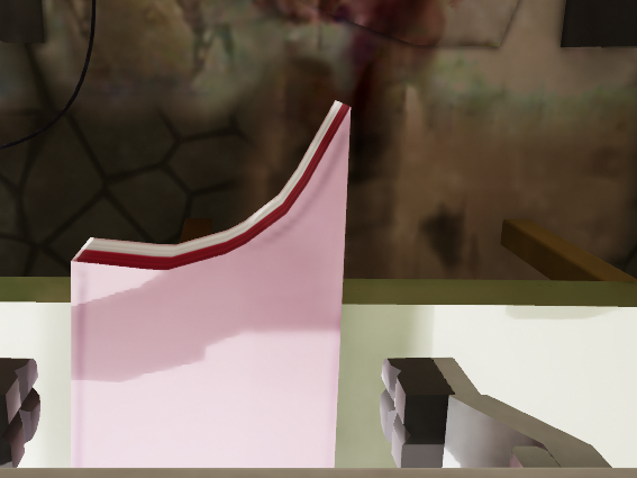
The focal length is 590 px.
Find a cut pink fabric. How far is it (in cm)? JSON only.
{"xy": [255, 298], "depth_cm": 13.4}
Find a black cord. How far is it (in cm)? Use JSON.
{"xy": [60, 115], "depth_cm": 102.2}
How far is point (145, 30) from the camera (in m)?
1.00
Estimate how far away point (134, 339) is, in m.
0.14
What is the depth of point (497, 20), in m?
0.98
